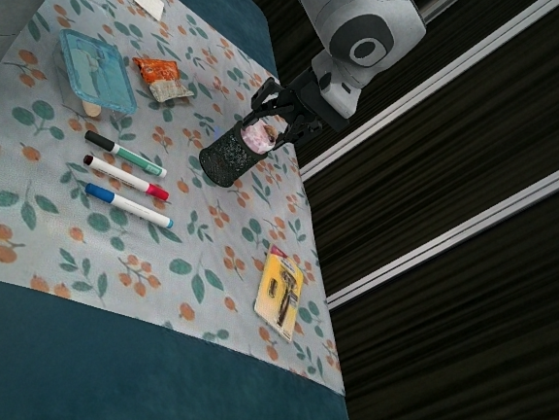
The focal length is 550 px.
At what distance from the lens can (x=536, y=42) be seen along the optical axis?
1364 mm

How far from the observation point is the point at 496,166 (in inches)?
49.99

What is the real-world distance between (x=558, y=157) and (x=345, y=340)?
621mm

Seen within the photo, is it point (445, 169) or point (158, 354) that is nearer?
point (158, 354)

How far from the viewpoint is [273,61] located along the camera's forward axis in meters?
1.580

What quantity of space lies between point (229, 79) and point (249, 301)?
60.2 centimetres

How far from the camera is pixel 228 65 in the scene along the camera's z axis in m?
1.336

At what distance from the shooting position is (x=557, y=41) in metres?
1.318

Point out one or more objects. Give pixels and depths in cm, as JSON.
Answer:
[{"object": "pink round container", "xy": [261, 140], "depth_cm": 97.0}, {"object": "black capped marker", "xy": [134, 157], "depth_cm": 86.2}, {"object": "black pen holder", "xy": [236, 131], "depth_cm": 97.7}, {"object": "clear plastic box", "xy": [62, 75], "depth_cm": 82.7}, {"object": "blue lid", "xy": [100, 85], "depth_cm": 84.3}, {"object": "blue capped pen", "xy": [156, 220], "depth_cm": 83.1}]

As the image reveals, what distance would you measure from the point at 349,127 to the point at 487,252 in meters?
0.702

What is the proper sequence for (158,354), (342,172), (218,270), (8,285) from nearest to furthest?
(8,285) < (158,354) < (218,270) < (342,172)

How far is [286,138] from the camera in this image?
99.1cm

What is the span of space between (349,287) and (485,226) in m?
0.371

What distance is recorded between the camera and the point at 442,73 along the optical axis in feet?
4.993

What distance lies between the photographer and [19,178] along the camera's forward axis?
2.276 feet

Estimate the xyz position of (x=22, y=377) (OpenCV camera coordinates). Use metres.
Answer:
(-0.266, 0.174, 0.568)

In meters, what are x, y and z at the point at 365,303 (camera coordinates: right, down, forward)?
(0.208, 0.227, 1.340)

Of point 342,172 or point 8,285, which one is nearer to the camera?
point 8,285
